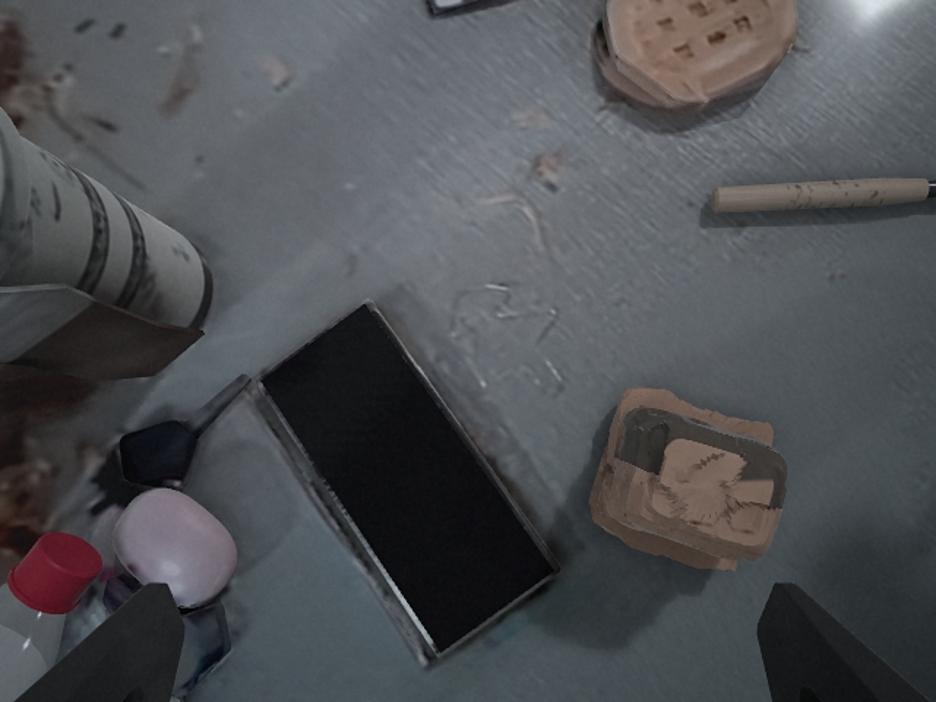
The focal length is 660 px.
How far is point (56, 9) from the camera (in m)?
0.39
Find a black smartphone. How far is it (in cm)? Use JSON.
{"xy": [413, 465], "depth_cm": 32.9}
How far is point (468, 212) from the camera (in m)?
0.35
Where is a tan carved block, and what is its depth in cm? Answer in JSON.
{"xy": [653, 459], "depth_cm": 25.3}
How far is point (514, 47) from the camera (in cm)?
35.9
